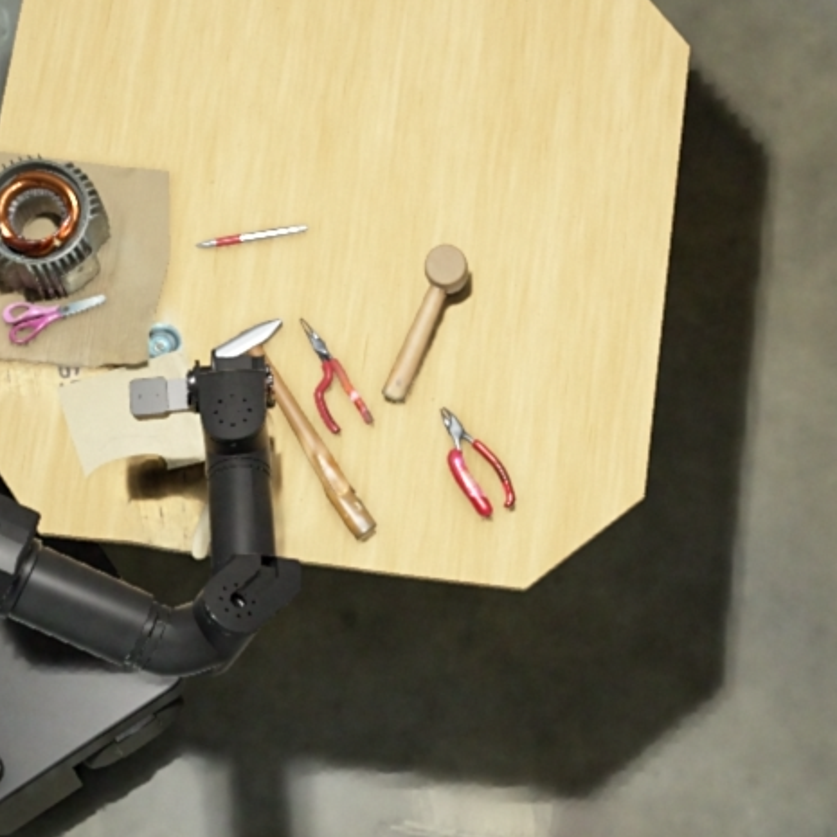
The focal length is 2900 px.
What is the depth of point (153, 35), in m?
3.929
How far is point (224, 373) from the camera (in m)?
3.377
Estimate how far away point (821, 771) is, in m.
4.464
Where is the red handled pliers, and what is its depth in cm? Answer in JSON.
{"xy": [458, 463], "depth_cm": 374.2}
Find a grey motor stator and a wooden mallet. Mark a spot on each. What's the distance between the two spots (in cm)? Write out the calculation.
Grey motor stator: at (38, 186), depth ≈ 373.3 cm
Wooden mallet: at (438, 272), depth ≈ 375.9 cm
Gap in the image plane ≈ 52.5 cm
Depth gap = 375.9 - 373.3 = 2.6 cm
Distance = sqrt(gap in the image plane^2 + depth gap^2) = sqrt(52.5^2 + 2.6^2) = 52.6 cm
